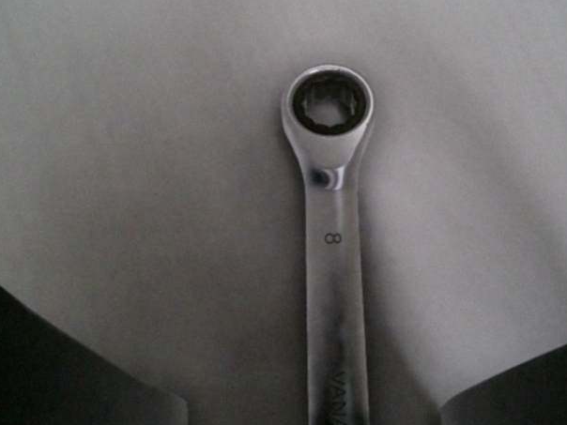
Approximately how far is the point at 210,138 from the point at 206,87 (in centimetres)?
1.2

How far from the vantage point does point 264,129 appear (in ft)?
0.387

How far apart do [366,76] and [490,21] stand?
0.104ft

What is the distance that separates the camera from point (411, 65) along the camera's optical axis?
12.0 cm

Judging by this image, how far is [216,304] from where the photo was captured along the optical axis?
4.32 inches

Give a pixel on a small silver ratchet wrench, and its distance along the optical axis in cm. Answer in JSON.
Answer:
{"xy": [340, 319], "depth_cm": 9.5}

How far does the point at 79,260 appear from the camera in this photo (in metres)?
0.113

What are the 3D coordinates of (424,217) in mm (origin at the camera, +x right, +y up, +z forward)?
(29, -1, 111)

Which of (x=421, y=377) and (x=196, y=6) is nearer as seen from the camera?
(x=421, y=377)

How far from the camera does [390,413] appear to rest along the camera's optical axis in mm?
103

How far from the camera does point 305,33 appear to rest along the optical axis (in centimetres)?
12.3

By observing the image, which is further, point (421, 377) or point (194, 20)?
point (194, 20)

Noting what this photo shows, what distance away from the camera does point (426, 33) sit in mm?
121

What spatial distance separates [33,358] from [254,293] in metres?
0.068

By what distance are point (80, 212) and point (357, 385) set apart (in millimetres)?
66

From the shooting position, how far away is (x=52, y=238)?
11.5 centimetres

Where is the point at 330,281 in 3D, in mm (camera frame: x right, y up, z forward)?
(8, -12, 97)
